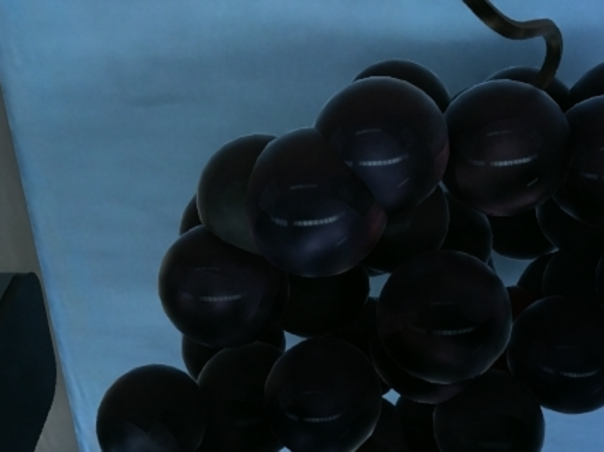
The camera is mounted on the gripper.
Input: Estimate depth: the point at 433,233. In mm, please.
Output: Close to 125 millimetres.
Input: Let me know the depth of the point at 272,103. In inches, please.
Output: Somewhere near 6.6 inches.
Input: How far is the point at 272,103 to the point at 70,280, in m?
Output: That's roughly 0.071 metres.
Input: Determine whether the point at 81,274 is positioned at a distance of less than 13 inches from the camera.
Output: Yep.
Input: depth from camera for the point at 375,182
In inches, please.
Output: Around 4.0 inches.
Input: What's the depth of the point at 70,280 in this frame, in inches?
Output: Around 7.8 inches.
